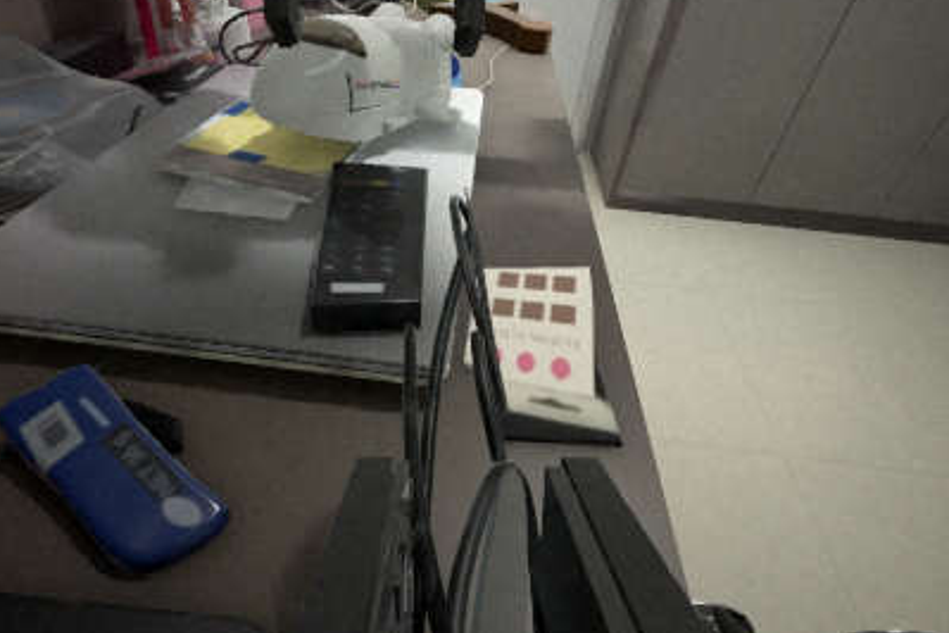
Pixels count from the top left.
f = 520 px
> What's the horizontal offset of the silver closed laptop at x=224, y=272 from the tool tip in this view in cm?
Probably 11.3 cm left.
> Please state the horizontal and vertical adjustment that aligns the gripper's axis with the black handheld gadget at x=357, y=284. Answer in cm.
Go 4.3 cm left and 1.7 cm up.
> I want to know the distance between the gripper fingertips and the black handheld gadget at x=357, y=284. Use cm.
Something like 15.5 cm.
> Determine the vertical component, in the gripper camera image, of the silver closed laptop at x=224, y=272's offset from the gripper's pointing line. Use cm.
I'd say 1.8 cm up.
